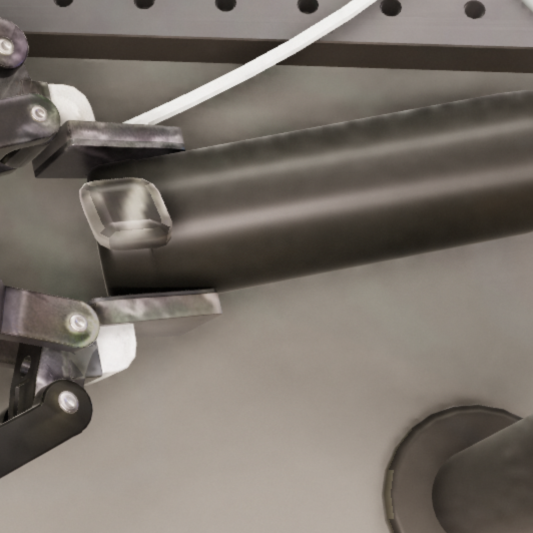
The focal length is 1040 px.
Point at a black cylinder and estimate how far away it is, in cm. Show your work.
Pixel: (462, 161)
Edges: (352, 120), (378, 262)
Size in the image = sqrt((378 - 352)^2 + (262 - 120)^2) = 144 px
True size: about 3.8 cm
Distance = focal length * true size / size in the image = 1040 * 3.8 / 144 = 27.4 cm
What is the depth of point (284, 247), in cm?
26.3
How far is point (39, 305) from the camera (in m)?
0.237
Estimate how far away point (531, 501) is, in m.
0.192
